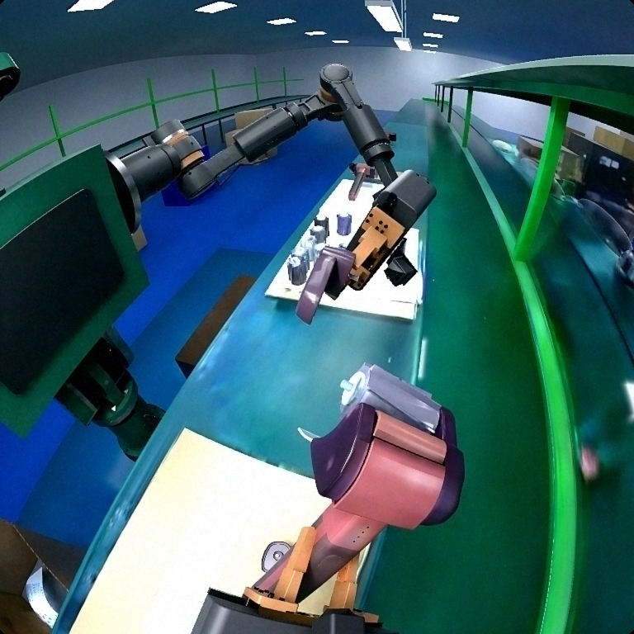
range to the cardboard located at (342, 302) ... 76.2 cm
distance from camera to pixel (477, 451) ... 47.8 cm
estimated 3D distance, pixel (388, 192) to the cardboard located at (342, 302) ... 49.1 cm
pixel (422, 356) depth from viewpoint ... 65.0 cm
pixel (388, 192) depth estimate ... 27.9 cm
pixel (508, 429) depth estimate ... 50.0 cm
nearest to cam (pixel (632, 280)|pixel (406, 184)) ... pixel (406, 184)
